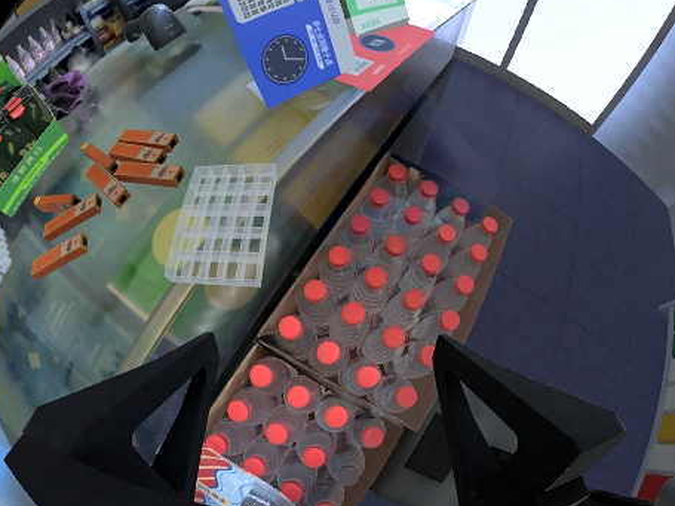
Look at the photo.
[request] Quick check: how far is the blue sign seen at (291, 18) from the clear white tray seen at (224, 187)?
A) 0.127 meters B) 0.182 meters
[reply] B) 0.182 meters
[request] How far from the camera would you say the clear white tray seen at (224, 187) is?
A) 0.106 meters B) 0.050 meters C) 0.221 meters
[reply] C) 0.221 meters
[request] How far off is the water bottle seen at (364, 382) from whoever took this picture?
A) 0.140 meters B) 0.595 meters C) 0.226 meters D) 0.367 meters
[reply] D) 0.367 meters
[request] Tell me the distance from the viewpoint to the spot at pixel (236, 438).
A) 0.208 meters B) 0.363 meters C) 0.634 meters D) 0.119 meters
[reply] B) 0.363 meters
